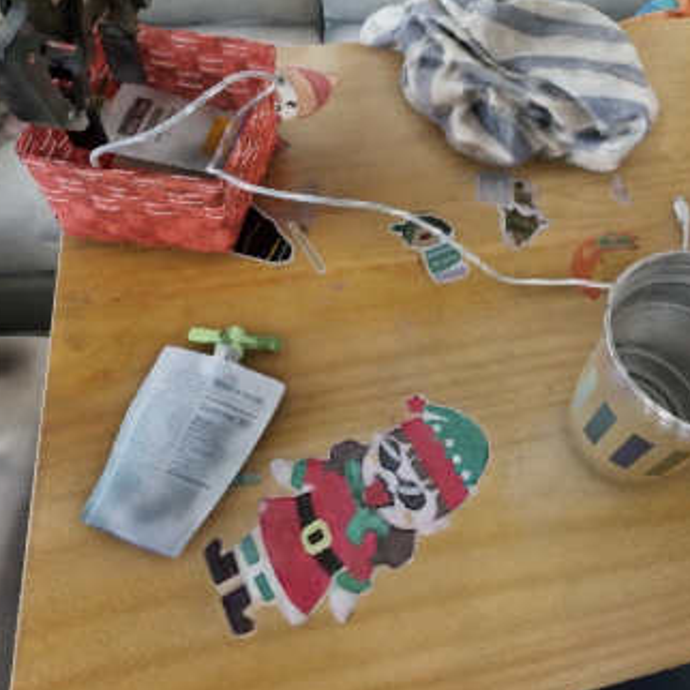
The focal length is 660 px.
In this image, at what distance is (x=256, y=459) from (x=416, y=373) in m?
0.107

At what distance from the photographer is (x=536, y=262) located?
45.9 cm

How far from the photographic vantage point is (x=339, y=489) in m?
0.394

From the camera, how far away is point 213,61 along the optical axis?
45.2cm

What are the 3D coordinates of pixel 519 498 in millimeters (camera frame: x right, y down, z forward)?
(101, 84, 390)

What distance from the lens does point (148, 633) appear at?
36.6cm

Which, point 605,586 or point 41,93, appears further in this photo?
point 605,586

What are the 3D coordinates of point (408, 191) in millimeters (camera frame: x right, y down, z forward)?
(48, -118, 488)

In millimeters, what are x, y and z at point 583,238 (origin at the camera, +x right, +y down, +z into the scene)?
(177, -79, 468)

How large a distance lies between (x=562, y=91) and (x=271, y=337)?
10.94 inches

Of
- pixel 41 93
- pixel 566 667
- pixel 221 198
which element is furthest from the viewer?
pixel 221 198

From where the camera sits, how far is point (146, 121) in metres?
0.460

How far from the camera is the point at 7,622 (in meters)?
1.002

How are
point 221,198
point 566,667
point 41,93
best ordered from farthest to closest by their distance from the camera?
1. point 221,198
2. point 566,667
3. point 41,93

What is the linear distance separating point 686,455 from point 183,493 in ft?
0.853

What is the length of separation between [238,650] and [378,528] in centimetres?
8.7

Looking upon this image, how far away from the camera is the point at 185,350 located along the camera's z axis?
0.419 meters

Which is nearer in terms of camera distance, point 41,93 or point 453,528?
point 41,93

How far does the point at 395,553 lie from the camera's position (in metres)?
0.379

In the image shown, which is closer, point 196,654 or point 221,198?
point 196,654

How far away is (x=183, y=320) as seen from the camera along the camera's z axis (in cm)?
44.1

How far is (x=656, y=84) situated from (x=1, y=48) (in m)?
0.513

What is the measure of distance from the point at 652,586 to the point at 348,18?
1299 millimetres
